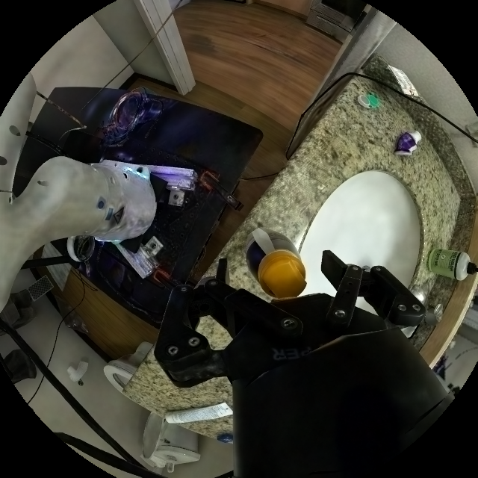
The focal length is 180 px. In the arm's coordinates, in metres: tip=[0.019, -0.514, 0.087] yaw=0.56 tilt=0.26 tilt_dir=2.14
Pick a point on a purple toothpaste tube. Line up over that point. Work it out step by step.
Purple toothpaste tube: pixel (405, 146)
Spot straight below the gripper: (272, 255)
Offset right in the picture ~ 0.373 m
Offset up in the picture ~ 0.205 m
Picture right, in the arm's axes = (cos(yaw), sin(yaw)) = (cos(0.56), sin(0.56)) = (0.847, 0.531)
Picture up, in the arm's axes = (-sin(yaw), cos(yaw)) = (-0.531, 0.847)
Move = offset right * picture right + offset up * picture up = 0.373 * (0.847, 0.531) + 0.205 * (-0.531, 0.847) = (0.207, 0.372) m
New position = tip + move = (0.019, -0.514) + (0.207, 0.372) = (0.226, -0.142) m
Distance to move = sqrt(0.207**2 + 0.372**2) = 0.426 m
Already lined up (within 0.02 m)? 0.426 >= 0.02, so no
